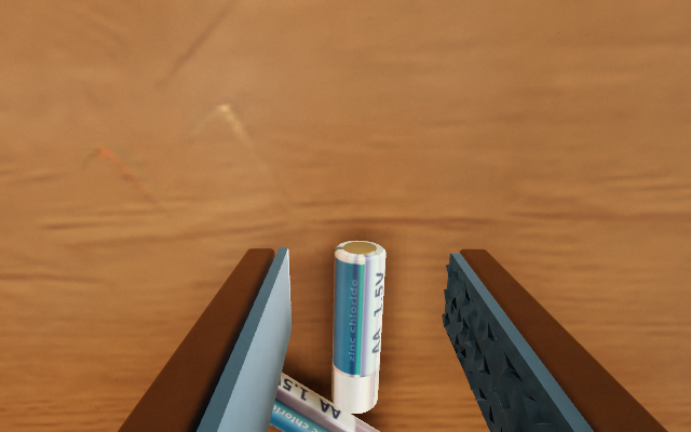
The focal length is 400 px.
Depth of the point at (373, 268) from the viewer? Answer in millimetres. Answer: 105 millimeters
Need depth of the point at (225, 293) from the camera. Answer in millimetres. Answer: 67 millimeters
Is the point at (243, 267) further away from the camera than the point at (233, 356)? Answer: Yep
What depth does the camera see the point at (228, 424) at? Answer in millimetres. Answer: 42 millimeters
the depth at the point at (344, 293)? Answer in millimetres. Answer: 107 millimeters
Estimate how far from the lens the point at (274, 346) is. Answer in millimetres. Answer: 70 millimeters
